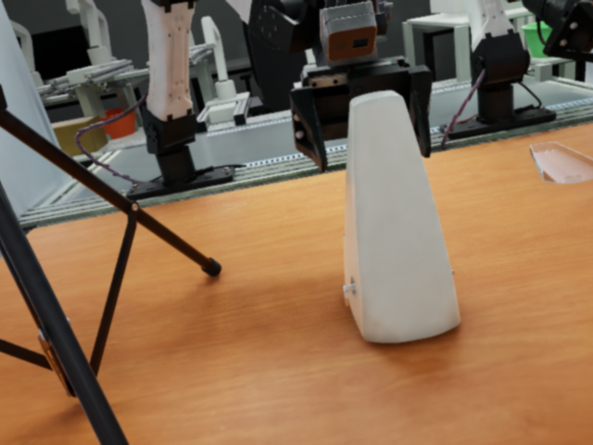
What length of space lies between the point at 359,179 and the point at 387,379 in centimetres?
15.6

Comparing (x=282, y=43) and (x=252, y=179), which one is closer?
(x=282, y=43)

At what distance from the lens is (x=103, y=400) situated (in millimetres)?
273

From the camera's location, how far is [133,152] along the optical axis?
133.2 centimetres

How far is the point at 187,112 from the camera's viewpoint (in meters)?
0.848

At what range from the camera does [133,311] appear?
541 millimetres

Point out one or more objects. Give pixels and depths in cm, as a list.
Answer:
- clear plastic metronome cover [567,162]: 68.6 cm
- white metronome [381,134]: 37.4 cm
- black music stand [41,293]: 28.0 cm

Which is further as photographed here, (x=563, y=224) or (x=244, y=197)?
(x=244, y=197)

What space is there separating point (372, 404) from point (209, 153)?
902 mm

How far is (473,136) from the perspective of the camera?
2.905ft

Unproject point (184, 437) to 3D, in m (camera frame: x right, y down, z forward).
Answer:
(-0.082, 0.157, 0.360)

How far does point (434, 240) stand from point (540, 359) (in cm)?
11.8

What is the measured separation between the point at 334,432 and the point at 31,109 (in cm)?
103.2

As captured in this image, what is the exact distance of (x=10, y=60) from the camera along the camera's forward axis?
103.3cm

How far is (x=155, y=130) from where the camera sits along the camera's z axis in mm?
841

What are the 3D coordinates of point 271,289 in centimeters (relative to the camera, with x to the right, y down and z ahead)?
(-2.6, 7.3, 52.8)

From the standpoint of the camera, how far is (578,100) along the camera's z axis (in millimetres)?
989
